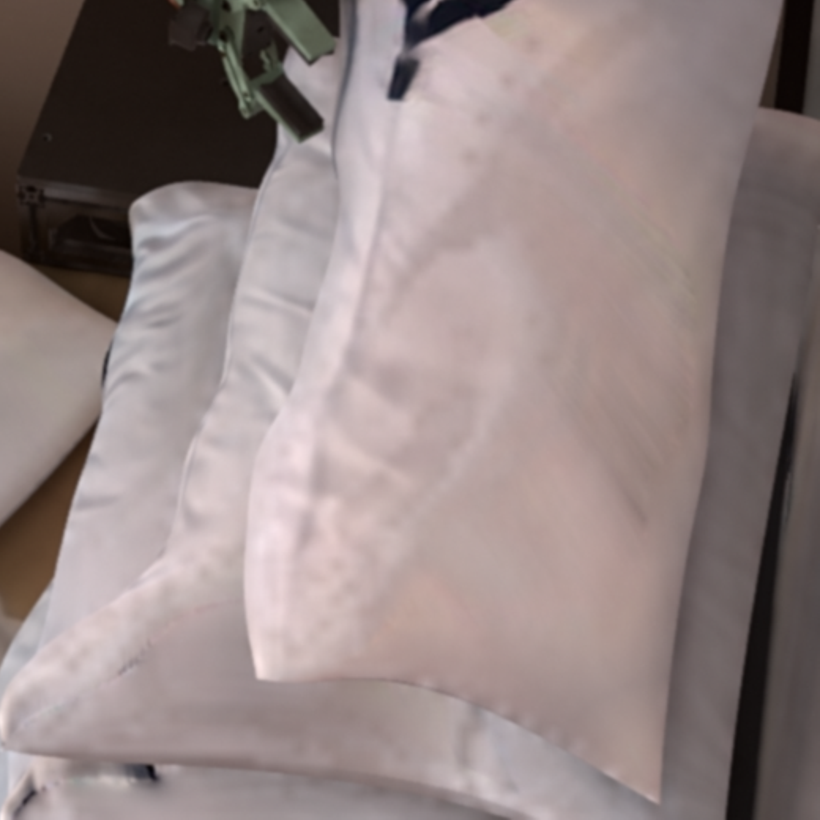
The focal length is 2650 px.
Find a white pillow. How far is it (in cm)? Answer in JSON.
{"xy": [499, 73], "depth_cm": 178.4}
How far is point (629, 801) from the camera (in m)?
1.625
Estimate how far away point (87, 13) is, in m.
2.736
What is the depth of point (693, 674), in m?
1.665
